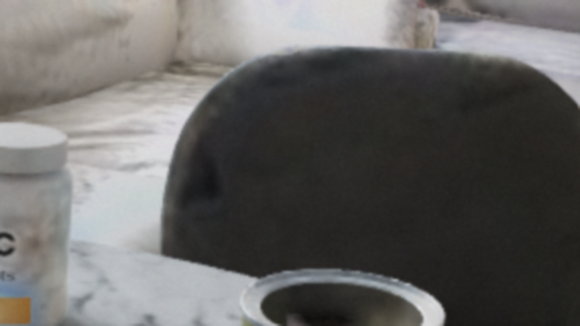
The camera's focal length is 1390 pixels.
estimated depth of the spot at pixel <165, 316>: 717mm
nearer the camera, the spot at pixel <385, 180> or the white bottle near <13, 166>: the white bottle near <13, 166>
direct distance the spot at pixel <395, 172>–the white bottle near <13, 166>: 612mm
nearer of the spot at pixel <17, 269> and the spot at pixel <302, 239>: the spot at pixel <17, 269>
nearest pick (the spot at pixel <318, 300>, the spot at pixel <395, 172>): the spot at pixel <318, 300>
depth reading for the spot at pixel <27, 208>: 658mm
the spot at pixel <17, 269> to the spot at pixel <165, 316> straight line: 88mm
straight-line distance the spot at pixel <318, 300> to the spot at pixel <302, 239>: 584mm
